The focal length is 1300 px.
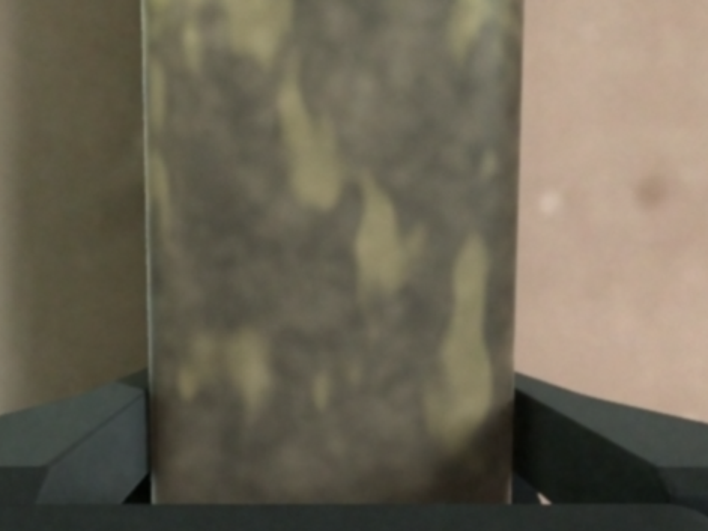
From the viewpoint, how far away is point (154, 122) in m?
0.14

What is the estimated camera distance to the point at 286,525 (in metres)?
0.10

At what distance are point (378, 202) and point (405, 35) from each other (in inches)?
0.69

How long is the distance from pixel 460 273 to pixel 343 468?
0.98 inches

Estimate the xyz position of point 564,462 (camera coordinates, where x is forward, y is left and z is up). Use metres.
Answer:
(0.128, -0.020, -0.019)

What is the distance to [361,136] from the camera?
0.14m

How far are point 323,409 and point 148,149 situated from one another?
1.32 inches

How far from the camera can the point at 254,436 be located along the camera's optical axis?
142 mm

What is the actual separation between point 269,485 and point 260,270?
0.95 inches

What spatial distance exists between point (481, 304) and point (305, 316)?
0.061 feet

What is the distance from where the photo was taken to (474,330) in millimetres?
140

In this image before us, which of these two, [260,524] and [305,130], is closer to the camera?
[260,524]

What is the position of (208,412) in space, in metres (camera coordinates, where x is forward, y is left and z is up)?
(0.141, 0.016, -0.016)

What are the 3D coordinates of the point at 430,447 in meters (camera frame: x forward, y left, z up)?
(0.143, -0.008, -0.020)

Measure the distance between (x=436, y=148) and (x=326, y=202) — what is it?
1.3 cm

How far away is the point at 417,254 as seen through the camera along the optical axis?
0.452ft

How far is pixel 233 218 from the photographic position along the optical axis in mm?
136

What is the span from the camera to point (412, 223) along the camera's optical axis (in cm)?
13.7

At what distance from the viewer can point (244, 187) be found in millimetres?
135

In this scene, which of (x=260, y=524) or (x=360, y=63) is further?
(x=360, y=63)

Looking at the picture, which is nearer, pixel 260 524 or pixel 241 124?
pixel 260 524
